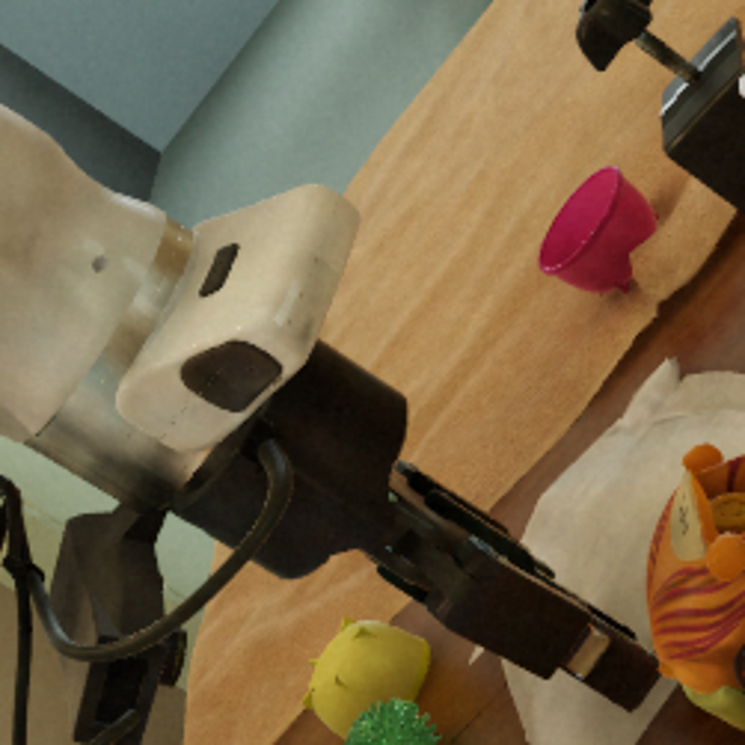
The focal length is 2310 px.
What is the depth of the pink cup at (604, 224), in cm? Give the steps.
True span ~ 5.5 cm
Edges: (576, 287), (625, 178)
Apparent span = sqrt((625 - 576)**2 + (287 - 178)**2) = 120 px
Distance from the camera = focal length * true span / apparent span = 2310 * 5.5 / 120 = 105.9 cm
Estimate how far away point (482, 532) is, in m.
0.777
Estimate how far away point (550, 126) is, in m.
1.315
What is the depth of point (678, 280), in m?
1.023
